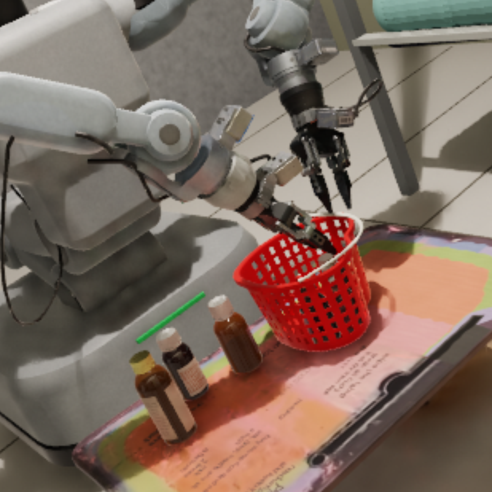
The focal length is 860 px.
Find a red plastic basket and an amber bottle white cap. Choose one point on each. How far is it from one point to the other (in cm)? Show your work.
Red plastic basket: at (269, 293), depth ≈ 120.0 cm
Amber bottle white cap: at (246, 362), depth ≈ 124.6 cm
Offset across the image ≈ 10.9 cm
Depth offset = 124.6 - 120.0 = 4.6 cm
Straight-line distance = √(offset across the image² + depth offset²) = √(10.9² + 4.6²) = 11.8 cm
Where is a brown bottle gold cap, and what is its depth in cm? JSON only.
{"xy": [166, 402], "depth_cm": 113.2}
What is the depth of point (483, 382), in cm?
146.5
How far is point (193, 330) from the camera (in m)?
1.618
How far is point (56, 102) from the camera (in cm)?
100.5
